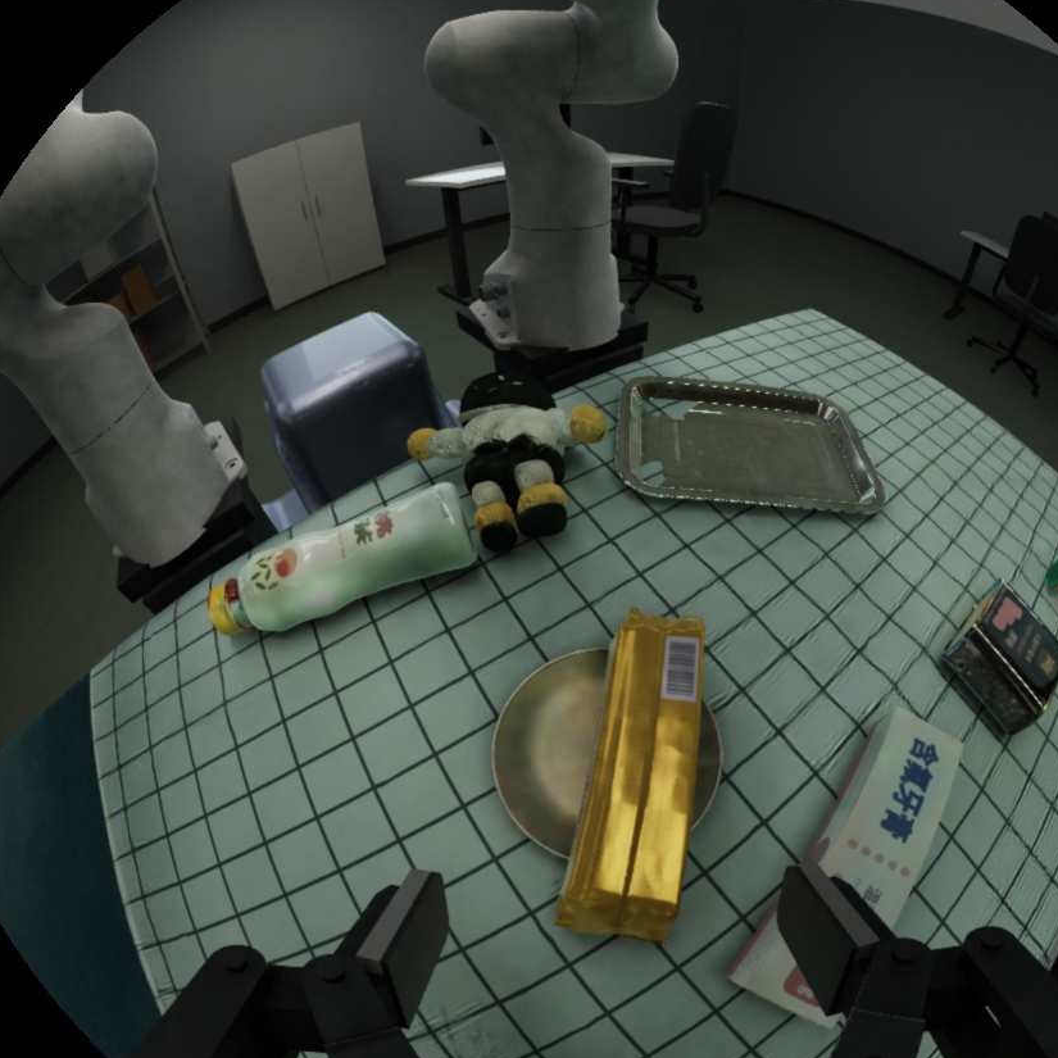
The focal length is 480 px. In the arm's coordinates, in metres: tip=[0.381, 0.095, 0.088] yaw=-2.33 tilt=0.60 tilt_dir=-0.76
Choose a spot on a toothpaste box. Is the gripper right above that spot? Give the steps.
Toothpaste box: pixel (906, 752)
Where the gripper would land: (605, 884)
Offset right in the image ≈ 0.174 m
Offset up in the image ≈ 0.051 m
Image right, in the arm's axes = (cos(yaw), sin(yaw)) = (cos(-2.33), sin(-2.33)) = (-0.688, -0.725)
Image up, in the arm's axes = (-sin(yaw), cos(yaw)) = (0.725, -0.688)
Move = offset right × image right + offset up × image up = 0.174 × (-0.688, -0.725) + 0.051 × (0.725, -0.688) = (-0.083, -0.161) m
Goal = tip + move = (0.381, 0.095) + (-0.083, -0.161) = (0.298, -0.066) m
Length of the move = √((-0.083)² + (-0.161)²) = 0.181 m
Lined up (within 0.02 m)? 0.181 ≥ 0.02, so no
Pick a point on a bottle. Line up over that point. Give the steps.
Bottle: pixel (343, 571)
Where the gripper would land: (605, 884)
Offset right in the image ≈ -0.173 m
Offset up in the image ≈ 0.176 m
Image right, in the arm's axes = (cos(yaw), sin(yaw)) = (cos(-2.33), sin(-2.33)) = (-0.688, -0.725)
Image up, in the arm's axes = (-sin(yaw), cos(yaw)) = (0.725, -0.688)
Move = offset right × image right + offset up × image up = -0.173 × (-0.688, -0.725) + 0.176 × (0.725, -0.688) = (0.247, 0.004) m
Goal = tip + move = (0.381, 0.095) + (0.247, 0.004) = (0.628, 0.099) m
Length of the move = √(0.247² + 0.004²) = 0.247 m
Lined up already (within 0.02 m)? 0.247 ≥ 0.02, so no
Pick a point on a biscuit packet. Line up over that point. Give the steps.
Biscuit packet: pixel (648, 708)
Where the gripper would land: (605, 884)
Offset right in the image ≈ 0.021 m
Offset up in the image ≈ 0.085 m
Image right, in the arm's axes = (cos(yaw), sin(yaw)) = (cos(-2.33), sin(-2.33)) = (-0.688, -0.725)
Image up, in the arm's axes = (-sin(yaw), cos(yaw)) = (0.725, -0.688)
Move = offset right × image right + offset up × image up = 0.021 × (-0.688, -0.725) + 0.085 × (0.725, -0.688) = (0.047, -0.074) m
Goal = tip + move = (0.381, 0.095) + (0.047, -0.074) = (0.428, 0.021) m
Length of the move = √(0.047² + (-0.074)²) = 0.088 m
Lined up already (within 0.02 m)? 0.088 ≥ 0.02, so no
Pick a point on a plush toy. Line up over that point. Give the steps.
Plush toy: pixel (514, 427)
Where the gripper would land: (605, 884)
Offset right in the image ≈ -0.064 m
Offset up in the image ≈ 0.295 m
Image right, in the arm's axes = (cos(yaw), sin(yaw)) = (cos(-2.33), sin(-2.33)) = (-0.688, -0.725)
Image up, in the arm's axes = (-sin(yaw), cos(yaw)) = (0.725, -0.688)
Move = offset right × image right + offset up × image up = -0.064 × (-0.688, -0.725) + 0.295 × (0.725, -0.688) = (0.258, -0.157) m
Goal = tip + move = (0.381, 0.095) + (0.258, -0.157) = (0.639, -0.062) m
Length of the move = √(0.258² + (-0.157)²) = 0.302 m
Lined up already (within 0.02 m)? 0.302 ≥ 0.02, so no
